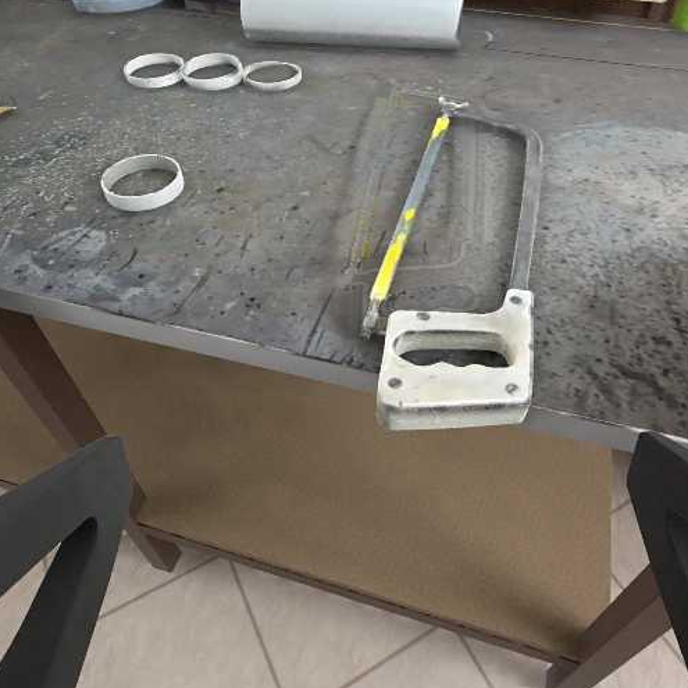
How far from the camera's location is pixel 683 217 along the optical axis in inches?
20.42

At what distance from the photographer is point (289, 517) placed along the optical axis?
3.362 ft

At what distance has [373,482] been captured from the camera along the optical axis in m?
1.06

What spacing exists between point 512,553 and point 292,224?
715mm

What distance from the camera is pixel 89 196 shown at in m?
0.57

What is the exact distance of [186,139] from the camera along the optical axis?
2.080 ft

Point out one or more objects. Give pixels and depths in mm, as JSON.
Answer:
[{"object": "hacksaw", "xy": [406, 407], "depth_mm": 363}, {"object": "grey plastic pipe", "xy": [355, 15], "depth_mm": 734}]

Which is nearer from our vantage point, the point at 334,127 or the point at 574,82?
the point at 334,127

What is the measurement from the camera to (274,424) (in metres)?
1.15

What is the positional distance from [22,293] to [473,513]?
79.8 cm

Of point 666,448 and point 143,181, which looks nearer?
point 666,448

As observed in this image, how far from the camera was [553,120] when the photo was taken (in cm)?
64.1

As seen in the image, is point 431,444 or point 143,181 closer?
point 143,181

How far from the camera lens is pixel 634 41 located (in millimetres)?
781

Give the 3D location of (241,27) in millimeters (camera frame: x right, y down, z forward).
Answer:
(-155, -478, 842)

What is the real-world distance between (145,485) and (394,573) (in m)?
0.47

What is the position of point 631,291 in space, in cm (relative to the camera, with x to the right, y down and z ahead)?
(23.8, -4.4, 45.9)

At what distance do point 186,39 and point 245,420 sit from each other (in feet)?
2.24
